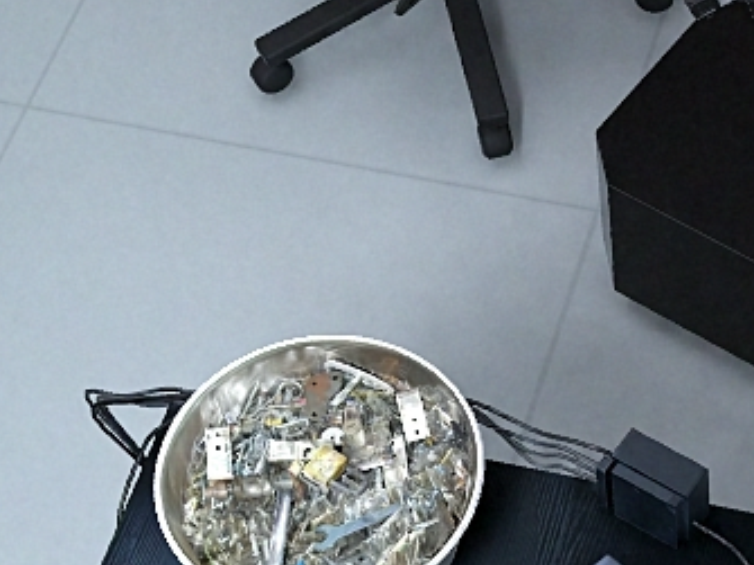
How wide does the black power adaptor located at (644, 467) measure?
0.11 m
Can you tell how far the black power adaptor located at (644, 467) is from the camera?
2.32 m
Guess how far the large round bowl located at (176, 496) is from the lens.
2.31 m
